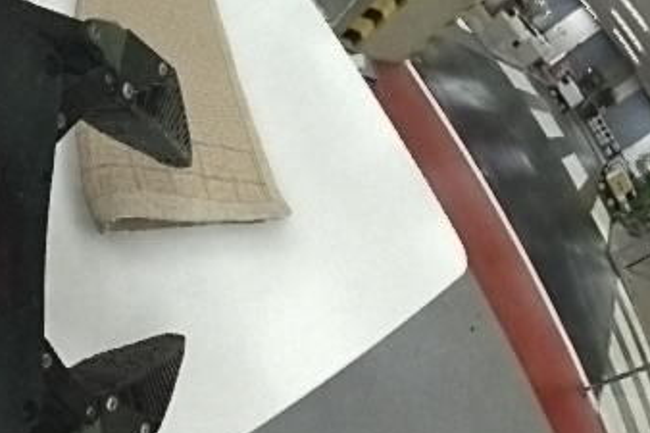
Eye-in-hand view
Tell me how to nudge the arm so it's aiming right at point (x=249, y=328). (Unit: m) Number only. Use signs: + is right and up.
[+0.003, -0.050]
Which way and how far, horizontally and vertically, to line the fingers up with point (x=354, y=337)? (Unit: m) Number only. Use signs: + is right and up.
[+0.072, -0.067]
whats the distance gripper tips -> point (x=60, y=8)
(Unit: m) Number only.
0.277
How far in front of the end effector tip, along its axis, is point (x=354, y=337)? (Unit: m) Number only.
0.154
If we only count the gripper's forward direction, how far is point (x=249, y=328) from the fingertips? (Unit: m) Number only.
0.086
